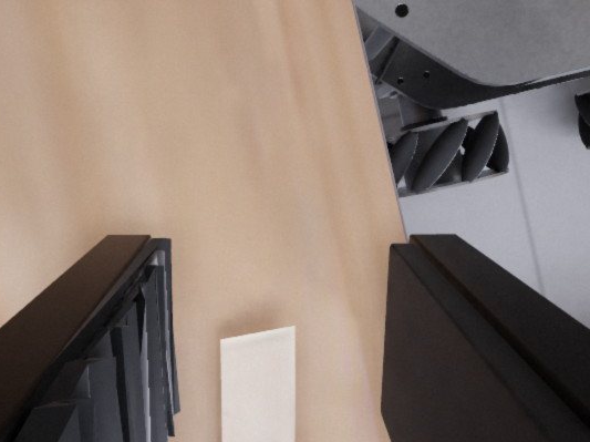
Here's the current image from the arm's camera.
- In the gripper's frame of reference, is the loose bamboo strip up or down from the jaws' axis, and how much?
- 1.3 cm down.
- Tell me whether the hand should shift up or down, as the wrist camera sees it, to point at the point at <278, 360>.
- Down.
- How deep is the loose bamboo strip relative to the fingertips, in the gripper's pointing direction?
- Roughly 1.1 cm.
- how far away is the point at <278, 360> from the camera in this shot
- Roughly 9.3 cm.
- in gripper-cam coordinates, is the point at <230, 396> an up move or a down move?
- Down.
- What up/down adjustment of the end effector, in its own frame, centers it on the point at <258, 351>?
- 1.0 cm down.
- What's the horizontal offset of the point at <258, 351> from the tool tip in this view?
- 0.3 cm to the left.
